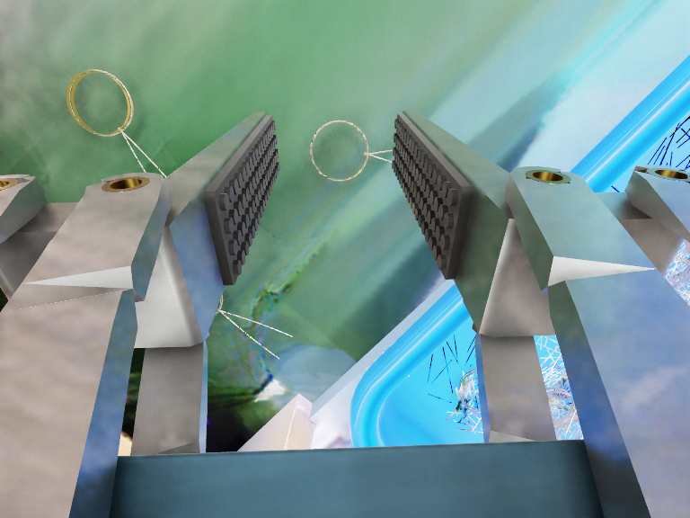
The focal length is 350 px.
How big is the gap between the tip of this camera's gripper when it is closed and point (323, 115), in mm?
44

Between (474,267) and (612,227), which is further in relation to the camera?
(474,267)

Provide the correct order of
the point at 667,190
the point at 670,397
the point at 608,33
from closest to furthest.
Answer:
the point at 670,397, the point at 667,190, the point at 608,33

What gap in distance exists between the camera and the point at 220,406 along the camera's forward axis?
0.209 metres

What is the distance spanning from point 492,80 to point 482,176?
0.126 meters

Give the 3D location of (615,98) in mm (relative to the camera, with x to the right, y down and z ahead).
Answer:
(127, -75, 166)

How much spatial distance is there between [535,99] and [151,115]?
178mm

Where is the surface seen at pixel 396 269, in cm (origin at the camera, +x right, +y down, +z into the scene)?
(2.7, 0.5, 18.8)

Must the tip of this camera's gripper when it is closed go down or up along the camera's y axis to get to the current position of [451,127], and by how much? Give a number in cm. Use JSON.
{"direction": "up", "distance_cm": 2.0}

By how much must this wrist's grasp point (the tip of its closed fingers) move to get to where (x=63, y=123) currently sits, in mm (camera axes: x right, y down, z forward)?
(-125, -20, 33)

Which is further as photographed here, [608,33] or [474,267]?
[608,33]

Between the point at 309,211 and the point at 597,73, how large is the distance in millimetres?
149

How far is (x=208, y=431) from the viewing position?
0.701 feet

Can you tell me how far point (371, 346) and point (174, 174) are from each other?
15.6 centimetres

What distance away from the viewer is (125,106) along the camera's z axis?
160 mm

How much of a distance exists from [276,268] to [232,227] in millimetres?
119

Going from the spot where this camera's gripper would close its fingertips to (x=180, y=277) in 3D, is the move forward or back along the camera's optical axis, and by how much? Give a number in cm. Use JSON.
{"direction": "back", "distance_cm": 7.6}

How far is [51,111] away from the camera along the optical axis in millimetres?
160

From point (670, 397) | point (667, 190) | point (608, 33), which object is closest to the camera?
point (670, 397)

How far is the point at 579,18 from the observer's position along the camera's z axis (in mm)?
156

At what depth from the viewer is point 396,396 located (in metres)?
0.193

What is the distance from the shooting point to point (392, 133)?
16.8 cm

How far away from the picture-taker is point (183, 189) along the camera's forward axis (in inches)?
2.37

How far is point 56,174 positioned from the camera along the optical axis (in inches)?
6.61

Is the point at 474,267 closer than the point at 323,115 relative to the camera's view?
Yes

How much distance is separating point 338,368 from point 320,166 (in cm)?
11.3

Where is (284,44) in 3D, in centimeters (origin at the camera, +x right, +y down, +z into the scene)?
(-2.7, -9.4, 15.5)
